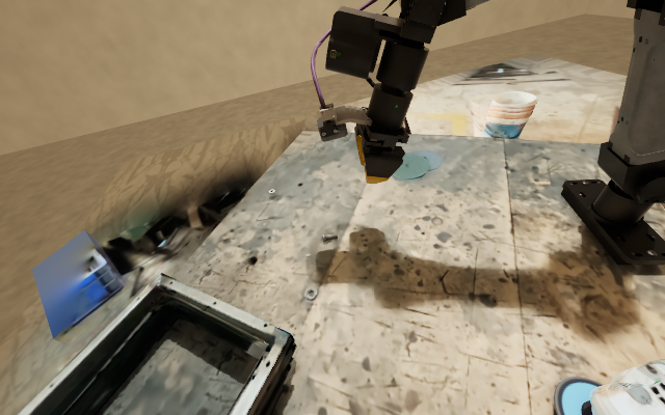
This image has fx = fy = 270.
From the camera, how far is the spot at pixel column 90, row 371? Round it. 36 centimeters.
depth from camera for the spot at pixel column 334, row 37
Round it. 33 centimeters.
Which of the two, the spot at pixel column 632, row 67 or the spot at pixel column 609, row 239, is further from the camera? The spot at pixel column 609, row 239.
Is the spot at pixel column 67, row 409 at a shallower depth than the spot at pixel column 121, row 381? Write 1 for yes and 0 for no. 1
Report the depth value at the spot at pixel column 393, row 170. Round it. 40 centimeters.
